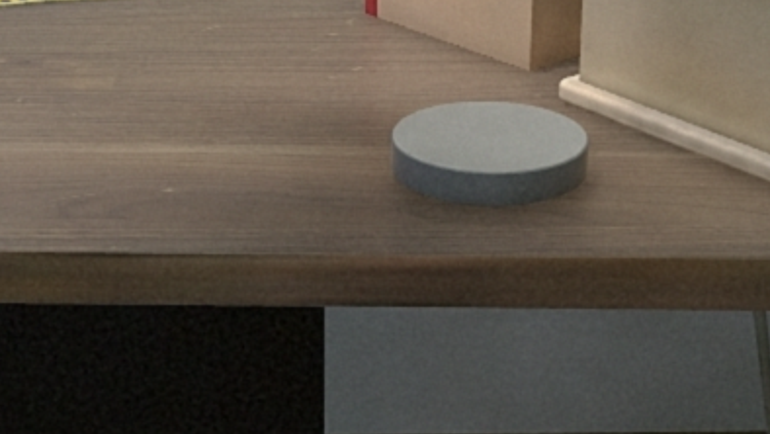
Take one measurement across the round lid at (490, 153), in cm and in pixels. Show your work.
Actual size ≈ 8.5 cm
Opposite edges: (391, 153), (587, 153)
Size in pixels = 587 - 391 = 196 px
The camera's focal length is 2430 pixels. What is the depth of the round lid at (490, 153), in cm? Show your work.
Distance = focal length · actual size / size in pixels = 2430 · 8.5 / 196 = 105.4 cm
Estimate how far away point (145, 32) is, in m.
1.246
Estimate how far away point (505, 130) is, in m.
1.072
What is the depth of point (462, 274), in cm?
99.0
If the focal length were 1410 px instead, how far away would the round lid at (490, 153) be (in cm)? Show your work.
Distance = focal length · actual size / size in pixels = 1410 · 8.5 / 196 = 61.1 cm
